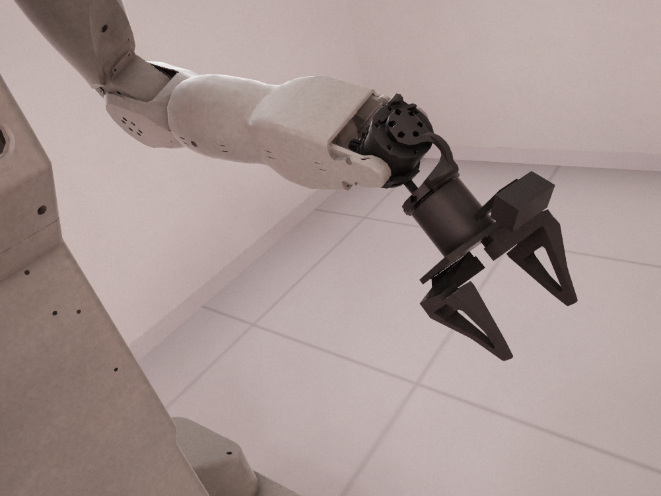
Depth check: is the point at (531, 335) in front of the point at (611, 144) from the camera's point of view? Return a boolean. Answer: True
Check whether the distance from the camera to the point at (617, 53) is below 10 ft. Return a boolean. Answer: True
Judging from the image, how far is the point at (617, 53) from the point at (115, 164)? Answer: 6.0 ft
